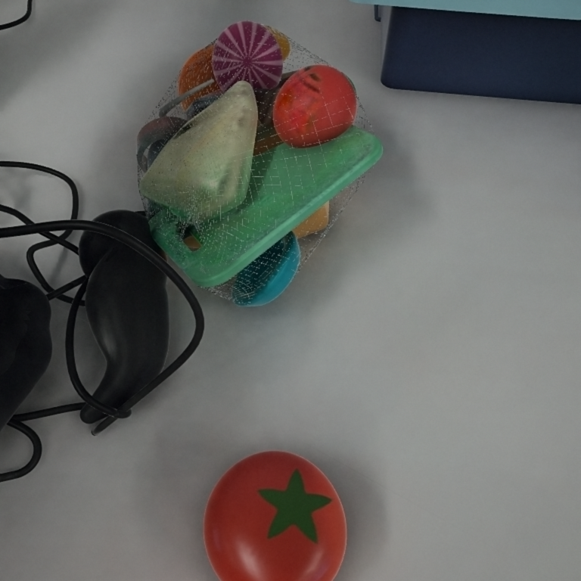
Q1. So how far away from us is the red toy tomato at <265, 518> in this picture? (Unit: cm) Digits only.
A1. 21.3

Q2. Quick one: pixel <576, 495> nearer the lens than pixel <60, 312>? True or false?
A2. true

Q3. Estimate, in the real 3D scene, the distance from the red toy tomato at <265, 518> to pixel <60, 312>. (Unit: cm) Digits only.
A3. 18.2

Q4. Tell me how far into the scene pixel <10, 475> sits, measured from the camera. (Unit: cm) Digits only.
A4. 26.3

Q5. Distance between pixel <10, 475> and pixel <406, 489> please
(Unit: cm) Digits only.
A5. 19.0

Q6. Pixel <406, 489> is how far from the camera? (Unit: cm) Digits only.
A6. 26.8

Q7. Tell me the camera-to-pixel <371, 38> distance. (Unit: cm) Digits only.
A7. 51.0

